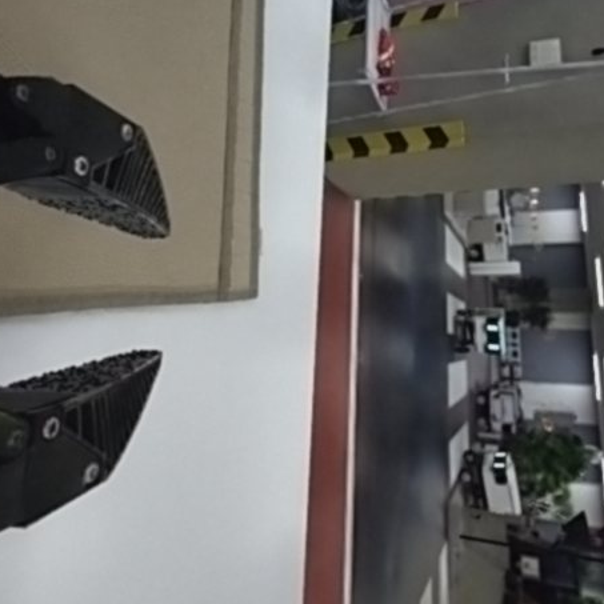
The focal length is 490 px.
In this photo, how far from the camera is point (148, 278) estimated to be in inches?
13.59

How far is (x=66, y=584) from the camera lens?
12.28 inches

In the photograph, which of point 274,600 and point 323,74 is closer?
point 274,600

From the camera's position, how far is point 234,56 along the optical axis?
0.420 meters

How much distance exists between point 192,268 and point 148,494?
0.155m

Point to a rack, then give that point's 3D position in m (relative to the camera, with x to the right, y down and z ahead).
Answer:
[372, 80], at (0.281, -0.893, 1.831)

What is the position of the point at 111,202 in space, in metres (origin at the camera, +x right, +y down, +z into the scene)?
(-0.056, -0.031, 0.147)

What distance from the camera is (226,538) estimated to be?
0.451 m

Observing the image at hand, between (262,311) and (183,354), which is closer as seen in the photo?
(183,354)

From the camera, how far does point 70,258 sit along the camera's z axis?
0.289 m

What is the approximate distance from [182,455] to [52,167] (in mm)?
311

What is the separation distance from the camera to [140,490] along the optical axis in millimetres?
358

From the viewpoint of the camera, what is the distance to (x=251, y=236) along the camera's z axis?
18.14 inches

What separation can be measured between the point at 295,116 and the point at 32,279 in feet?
1.193

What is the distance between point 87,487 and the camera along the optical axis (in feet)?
0.485

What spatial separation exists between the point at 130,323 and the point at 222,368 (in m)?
0.113

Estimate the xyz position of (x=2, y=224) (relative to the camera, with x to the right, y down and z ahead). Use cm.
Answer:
(-14.8, -4.1, 25.3)

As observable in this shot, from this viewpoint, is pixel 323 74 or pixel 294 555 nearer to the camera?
pixel 294 555
